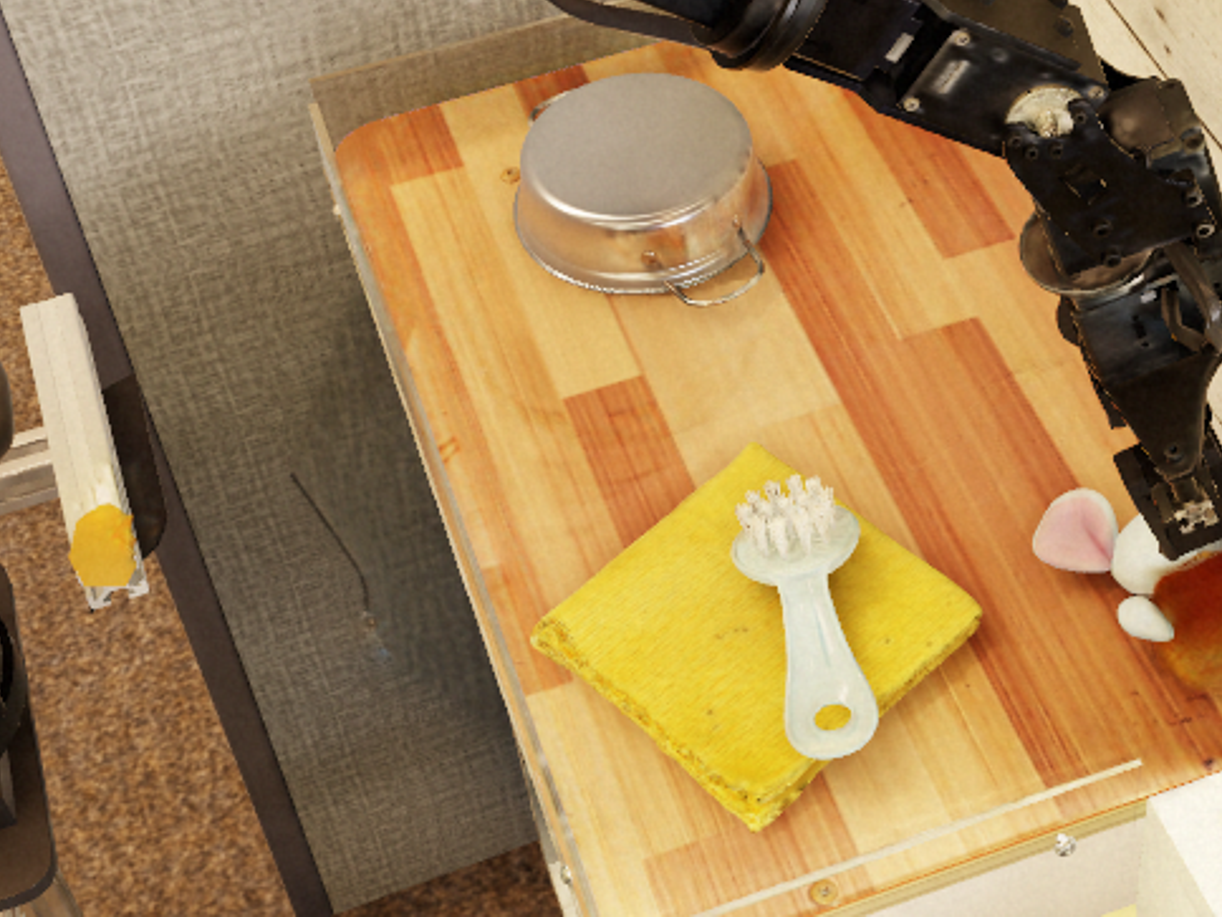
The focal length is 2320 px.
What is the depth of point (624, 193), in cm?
82.7
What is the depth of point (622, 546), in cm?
75.6
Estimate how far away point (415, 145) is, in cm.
90.1
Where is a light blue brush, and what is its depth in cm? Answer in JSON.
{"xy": [768, 544], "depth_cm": 72.3}
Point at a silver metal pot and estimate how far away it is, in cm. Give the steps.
Pixel: (685, 190)
Opposite edges: (520, 167), (772, 203)
Span in the image = sqrt((772 - 520)^2 + (203 - 167)^2) = 255 px
Real span ≈ 9.3 cm
Depth = focal length * real span / span in the image = 2320 * 9.3 / 255 = 84.6 cm
